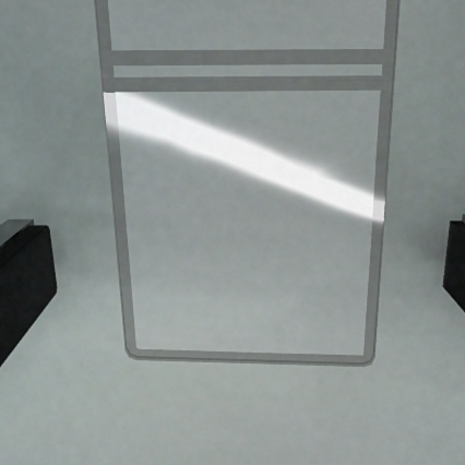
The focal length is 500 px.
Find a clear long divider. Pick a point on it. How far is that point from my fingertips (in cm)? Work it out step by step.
Where the fingertips would meet: pixel (250, 255), depth ≈ 8.4 cm
Clear long divider: pixel (230, 56), depth ≈ 8.1 cm
Forward = object depth − fingertip depth = 8.1 − 8.4 = -0.3 cm
Right of the fingertips ≈ -0.3 cm
Down from the fingertips ≈ -3.3 cm
Total distance = √(forward² + right² + down²) = √((-0.3)² + (-0.3)² + (-3.3)²) = 3.3 cm
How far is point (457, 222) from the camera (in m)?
0.082
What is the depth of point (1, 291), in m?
0.065
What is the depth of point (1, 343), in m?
0.065
